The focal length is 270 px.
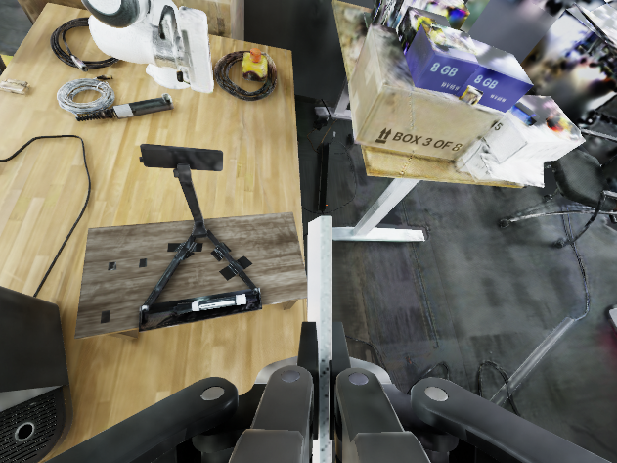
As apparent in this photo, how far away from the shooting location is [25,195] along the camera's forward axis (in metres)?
0.721

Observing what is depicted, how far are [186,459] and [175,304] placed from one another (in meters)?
0.478

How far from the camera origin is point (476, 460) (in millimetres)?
62

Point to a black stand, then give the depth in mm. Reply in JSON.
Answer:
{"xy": [158, 153], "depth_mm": 397}

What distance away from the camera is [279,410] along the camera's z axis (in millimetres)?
62

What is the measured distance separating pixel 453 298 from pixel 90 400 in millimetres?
1767

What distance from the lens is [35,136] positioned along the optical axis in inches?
31.26

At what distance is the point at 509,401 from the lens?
4.845 ft

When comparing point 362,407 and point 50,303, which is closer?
point 362,407

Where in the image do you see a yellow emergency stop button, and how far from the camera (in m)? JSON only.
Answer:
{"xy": [257, 64], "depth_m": 1.048}

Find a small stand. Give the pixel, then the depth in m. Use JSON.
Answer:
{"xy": [137, 271], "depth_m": 0.513}

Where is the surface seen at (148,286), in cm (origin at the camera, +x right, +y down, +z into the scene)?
(-28.8, 9.9, 50.6)

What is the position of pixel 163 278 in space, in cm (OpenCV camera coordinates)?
(-26.2, 8.6, 50.9)

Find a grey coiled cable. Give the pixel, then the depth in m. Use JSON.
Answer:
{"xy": [66, 89], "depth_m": 0.854}

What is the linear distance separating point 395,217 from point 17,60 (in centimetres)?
187.8

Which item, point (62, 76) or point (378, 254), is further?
point (378, 254)

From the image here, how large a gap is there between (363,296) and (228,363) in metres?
1.059

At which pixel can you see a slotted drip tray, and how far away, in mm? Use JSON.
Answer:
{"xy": [59, 414], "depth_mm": 536}

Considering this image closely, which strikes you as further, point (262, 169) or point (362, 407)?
point (262, 169)

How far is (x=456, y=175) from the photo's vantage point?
3.473ft

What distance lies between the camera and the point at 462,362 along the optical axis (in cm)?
152.9

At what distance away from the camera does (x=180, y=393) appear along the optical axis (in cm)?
6.8
